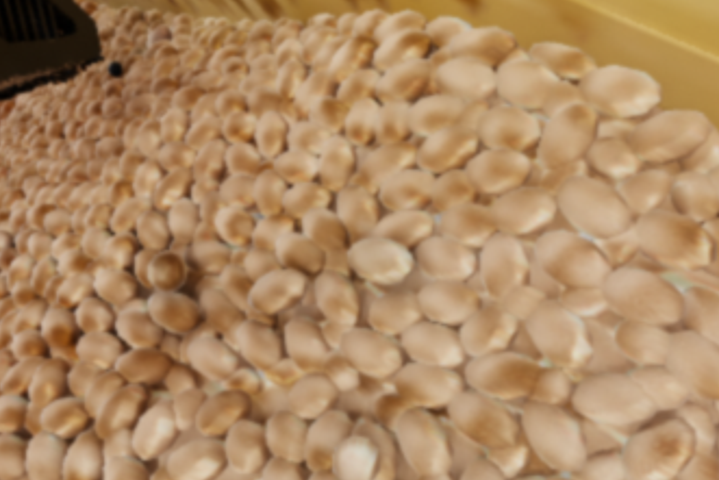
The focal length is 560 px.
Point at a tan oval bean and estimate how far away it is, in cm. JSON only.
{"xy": [370, 255], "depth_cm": 13.9}
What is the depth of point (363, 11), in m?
0.181
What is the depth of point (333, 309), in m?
0.147
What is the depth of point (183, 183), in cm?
18.9
